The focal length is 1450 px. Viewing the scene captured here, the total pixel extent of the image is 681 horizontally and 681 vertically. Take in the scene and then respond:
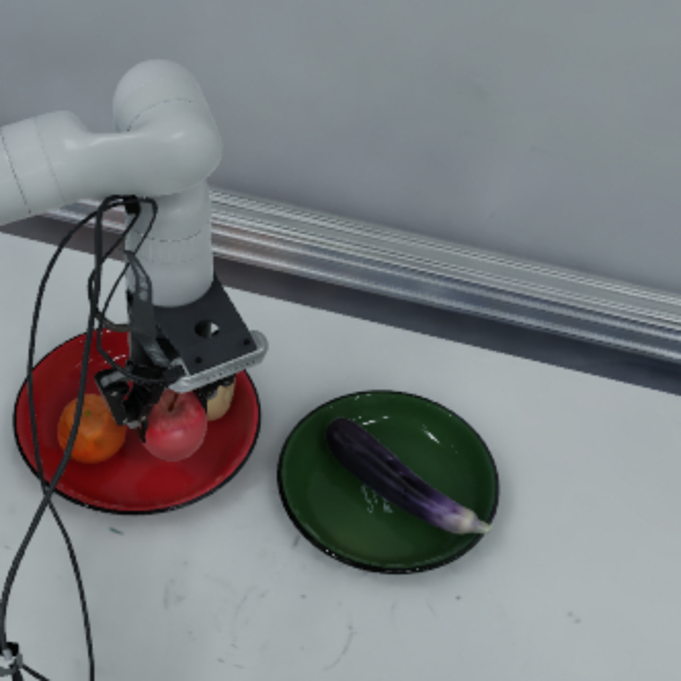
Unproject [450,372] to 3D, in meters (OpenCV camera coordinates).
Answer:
(0.121, 0.035, 1.593)

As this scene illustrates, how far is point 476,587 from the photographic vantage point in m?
1.412

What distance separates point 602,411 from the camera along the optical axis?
1574 mm

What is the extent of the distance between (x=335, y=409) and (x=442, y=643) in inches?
10.91

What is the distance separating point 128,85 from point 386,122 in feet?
1.938

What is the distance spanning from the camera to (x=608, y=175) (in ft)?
5.406

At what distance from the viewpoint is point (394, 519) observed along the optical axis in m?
1.452

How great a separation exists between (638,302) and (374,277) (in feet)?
1.060

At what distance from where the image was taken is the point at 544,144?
5.374 ft

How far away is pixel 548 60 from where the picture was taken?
155.4 cm

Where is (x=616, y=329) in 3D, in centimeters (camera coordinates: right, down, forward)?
(33.4, -1.4, 173.7)

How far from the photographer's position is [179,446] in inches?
54.79

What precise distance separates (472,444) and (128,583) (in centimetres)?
37.6

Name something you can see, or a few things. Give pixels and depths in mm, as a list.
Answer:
- purple eggplant (431,505): 1416 mm

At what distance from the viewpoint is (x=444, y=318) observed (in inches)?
74.21
